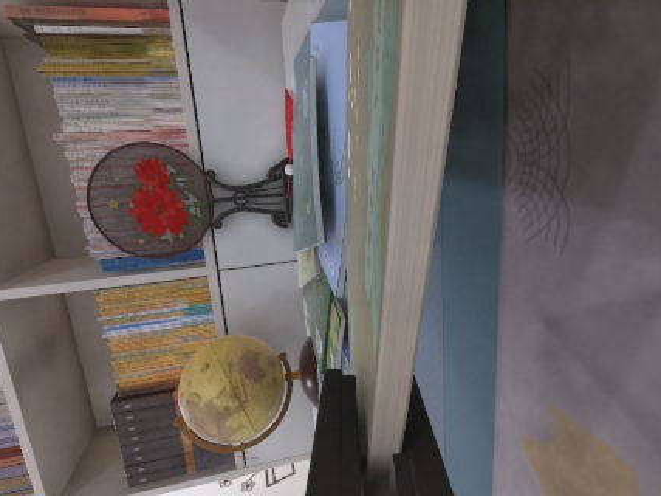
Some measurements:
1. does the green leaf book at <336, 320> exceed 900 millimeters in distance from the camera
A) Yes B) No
B
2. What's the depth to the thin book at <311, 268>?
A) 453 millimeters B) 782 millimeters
A
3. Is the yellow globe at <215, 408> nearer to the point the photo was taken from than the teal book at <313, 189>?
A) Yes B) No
B
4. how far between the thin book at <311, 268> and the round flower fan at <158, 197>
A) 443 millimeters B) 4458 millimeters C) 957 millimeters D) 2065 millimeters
A
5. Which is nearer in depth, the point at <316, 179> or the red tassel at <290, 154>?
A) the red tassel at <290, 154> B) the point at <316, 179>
B
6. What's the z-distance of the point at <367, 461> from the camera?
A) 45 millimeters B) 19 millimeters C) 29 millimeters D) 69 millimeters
D
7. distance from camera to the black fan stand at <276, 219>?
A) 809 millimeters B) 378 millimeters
A
